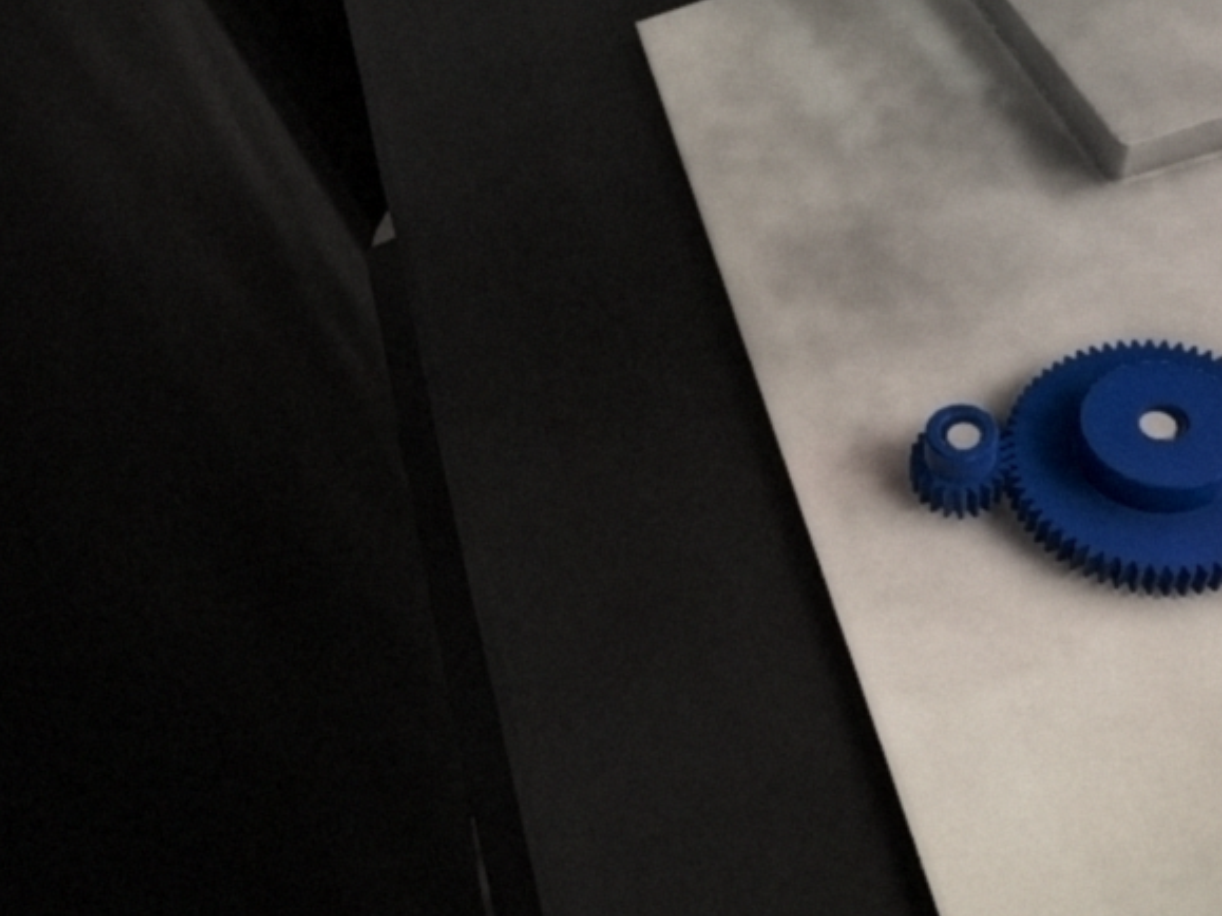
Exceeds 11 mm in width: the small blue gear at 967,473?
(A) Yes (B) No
(A)
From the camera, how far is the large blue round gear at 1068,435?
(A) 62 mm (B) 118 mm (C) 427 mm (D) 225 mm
(D)
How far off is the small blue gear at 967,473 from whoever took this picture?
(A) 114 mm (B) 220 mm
(B)
